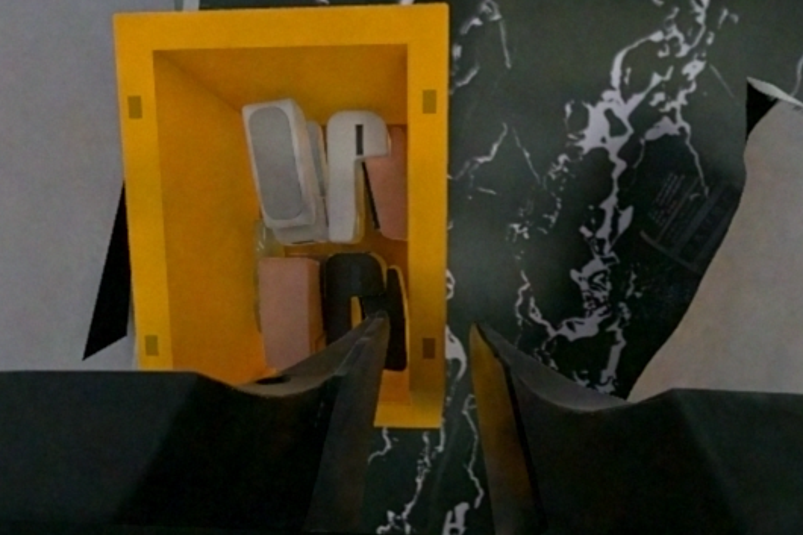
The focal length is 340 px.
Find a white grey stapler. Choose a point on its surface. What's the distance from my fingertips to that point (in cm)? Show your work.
Where the fingertips would meet: pixel (430, 317), depth ~ 13.8 cm
White grey stapler: pixel (296, 168), depth ~ 15.4 cm
Forward = object depth - fingertip depth = 15.4 - 13.8 = 1.6 cm
Right of the fingertips ~ -6.0 cm
Down from the fingertips ~ -6.5 cm
Straight-line distance = sqrt(forward**2 + right**2 + down**2) = sqrt(1.6**2 + (-6.0)**2 + (-6.5)**2) = 9.0 cm
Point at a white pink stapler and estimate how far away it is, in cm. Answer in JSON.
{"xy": [370, 144], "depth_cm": 17.0}
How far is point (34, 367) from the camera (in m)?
0.198
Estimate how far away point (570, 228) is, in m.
0.196
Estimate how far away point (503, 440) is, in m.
0.092
